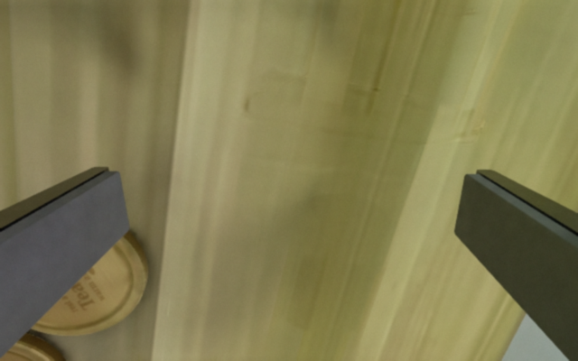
To be in line with the point at [326, 287], the fingertips should slide 2.2 centimeters right.
For the arm to point straight at the point at [277, 3], its up/down shift in the gripper's own frame is 6.2 centimeters up.
The distance from the fingertips to the point at [447, 88] is 14.6 centimeters.
The along-axis distance from the fingertips to the point at [277, 3] works out to 9.4 centimeters.
I need to move sideways to line up with the point at [277, 3], and the move is 0.8 centimeters left.
Along the gripper's pointing direction, the point at [326, 287] lies ahead of the fingertips by 10.2 centimeters.
Seen from the hand camera, aiming at the point at [326, 287] calls for a shift down.
